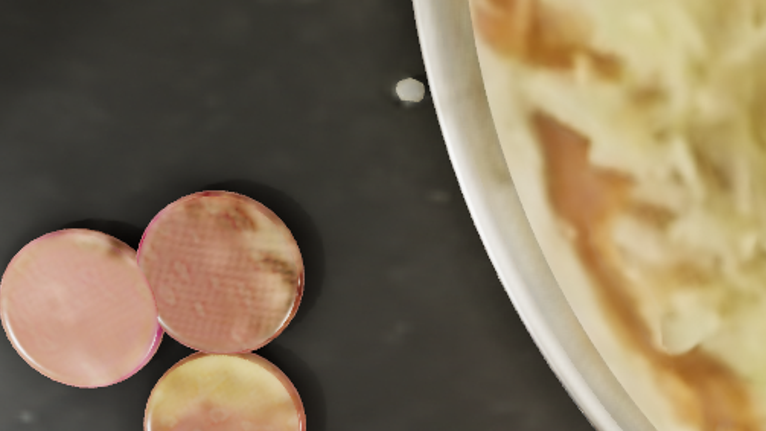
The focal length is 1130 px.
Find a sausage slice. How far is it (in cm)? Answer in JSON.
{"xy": [244, 404], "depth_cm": 24.0}
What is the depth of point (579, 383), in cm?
23.3
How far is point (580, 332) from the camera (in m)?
0.23
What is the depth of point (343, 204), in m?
0.23
